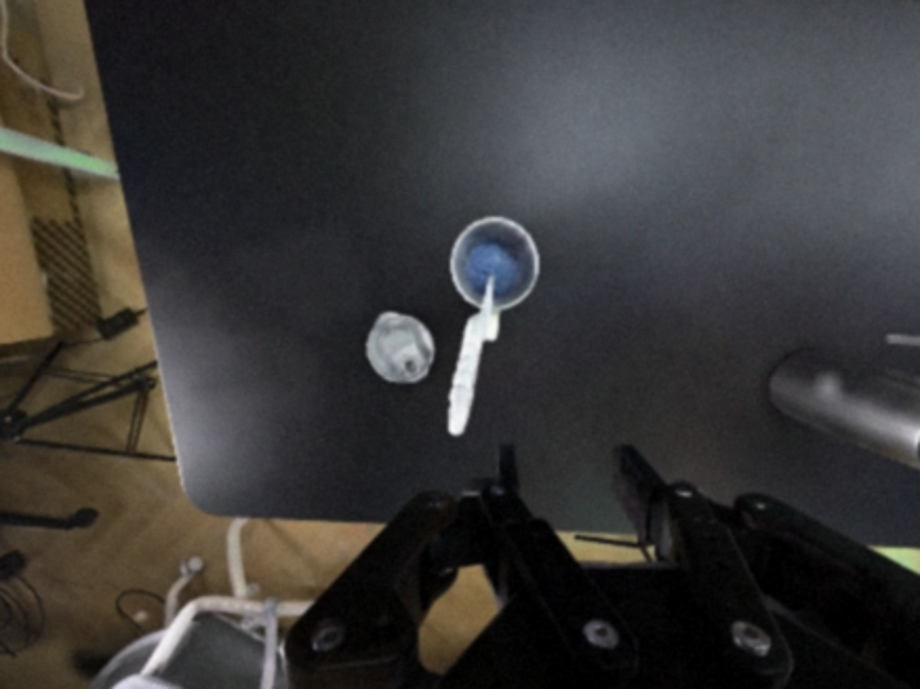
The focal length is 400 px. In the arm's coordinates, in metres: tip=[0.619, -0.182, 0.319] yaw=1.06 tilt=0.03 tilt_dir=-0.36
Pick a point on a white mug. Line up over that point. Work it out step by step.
White mug: at (527, 239)
Where the gripper would land: (512, 330)
Error right in the picture ~ 0.005 m
Error up in the picture ~ 0.106 m
Picture right, in the arm's axes = (cos(yaw), sin(yaw)) = (cos(1.06), sin(1.06)) = (0.489, 0.872)
Picture up, in the arm's axes = (-sin(yaw), cos(yaw)) = (-0.872, 0.489)
Move = error right * picture right + error up * picture up = 0.005 * (0.489, 0.872) + 0.106 * (-0.872, 0.489) = (-0.090, 0.056) m
Target = tip + move = (0.619, -0.182) + (-0.090, 0.056) = (0.529, -0.126) m
Distance to move = sqrt((-0.090)**2 + 0.056**2) = 0.106 m
Already lined up (within 0.02 m)? 0.106 >= 0.02, so no
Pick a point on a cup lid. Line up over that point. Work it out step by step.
Cup lid: at (394, 359)
Where the gripper would land: (512, 330)
Error right in the picture ~ -0.157 m
Error up in the picture ~ -0.037 m
Picture right, in the arm's axes = (cos(yaw), sin(yaw)) = (cos(1.06), sin(1.06)) = (0.489, 0.872)
Picture up, in the arm's axes = (-sin(yaw), cos(yaw)) = (-0.872, 0.489)
Move = error right * picture right + error up * picture up = -0.157 * (0.489, 0.872) + (-0.037) * (-0.872, 0.489) = (-0.045, -0.155) m
Target = tip + move = (0.619, -0.182) + (-0.045, -0.155) = (0.574, -0.337) m
Distance to move = sqrt((-0.045)**2 + (-0.155)**2) = 0.161 m
Already lined up (within 0.02 m)? 0.161 >= 0.02, so no
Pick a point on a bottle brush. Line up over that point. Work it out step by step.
Bottle brush: at (502, 262)
Where the gripper would land: (512, 330)
Error right in the picture ~ -0.018 m
Error up in the picture ~ 0.085 m
Picture right, in the arm's axes = (cos(yaw), sin(yaw)) = (cos(1.06), sin(1.06)) = (0.489, 0.872)
Picture up, in the arm's axes = (-sin(yaw), cos(yaw)) = (-0.872, 0.489)
Move = error right * picture right + error up * picture up = -0.018 * (0.489, 0.872) + 0.085 * (-0.872, 0.489) = (-0.083, 0.026) m
Target = tip + move = (0.619, -0.182) + (-0.083, 0.026) = (0.536, -0.156) m
Distance to move = sqrt((-0.083)**2 + 0.026**2) = 0.087 m
Already lined up (within 0.02 m)? 0.087 >= 0.02, so no
